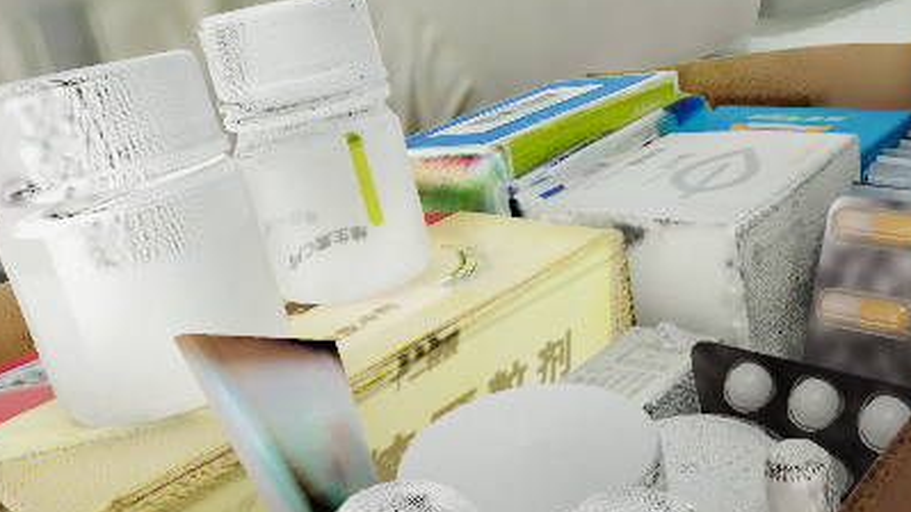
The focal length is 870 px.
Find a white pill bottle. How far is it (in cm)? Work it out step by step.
Pixel: (106, 289)
Endpoints: (113, 189), (181, 413)
Apparent span = sqrt((181 - 113)^2 + (413 - 189)^2) = 234 px
True span ≈ 3.9 cm
Distance = focal length * true span / apparent span = 870 * 3.9 / 234 = 14.5 cm
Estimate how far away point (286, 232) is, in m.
0.183
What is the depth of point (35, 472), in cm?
13.7
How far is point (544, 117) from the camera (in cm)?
26.0
